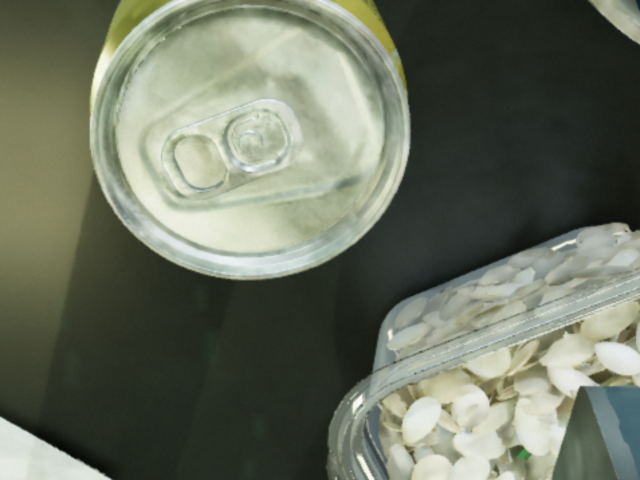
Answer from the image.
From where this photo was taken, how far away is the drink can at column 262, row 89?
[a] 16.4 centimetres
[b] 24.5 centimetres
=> a
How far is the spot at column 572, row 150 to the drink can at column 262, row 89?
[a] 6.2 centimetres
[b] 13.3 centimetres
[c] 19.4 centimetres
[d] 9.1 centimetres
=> c
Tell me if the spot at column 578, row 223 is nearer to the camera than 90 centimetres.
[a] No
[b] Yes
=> b
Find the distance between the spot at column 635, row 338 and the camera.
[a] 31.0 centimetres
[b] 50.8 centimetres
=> a
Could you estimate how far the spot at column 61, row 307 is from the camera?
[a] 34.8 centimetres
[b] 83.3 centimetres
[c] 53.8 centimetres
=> a
